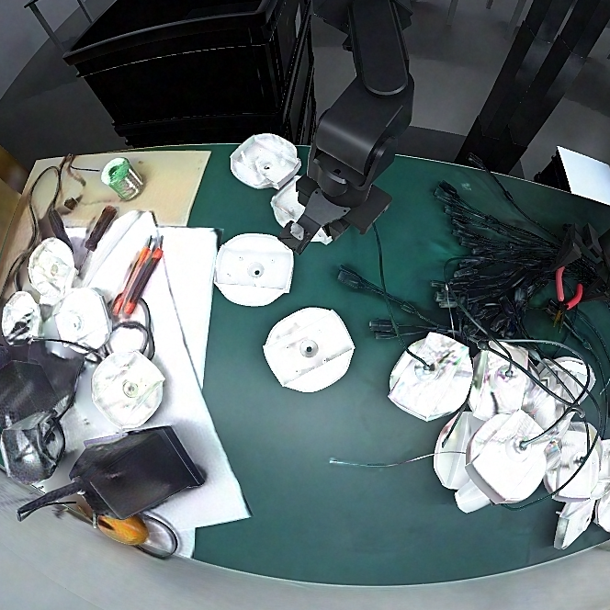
Compute the depth of the plastic housing at <333, 332> in camera coordinates. -> 442 millimetres
Calculate the distance from point <129, 298> to point <154, 524>. -> 362 millimetres
Please verify whether the lens is less than 320 millimetres from the dark red screwdriver at <101, 224>. Return a boolean. -> false
I want to know how far the black box at <120, 468> is from the camera. -> 348 millimetres
how much farther is point <456, 114> compared to point <129, 298> -> 947 millimetres
How far do you reckon the plastic housing at <333, 332> is from the dark red screwdriver at <101, 224>? -> 438 millimetres
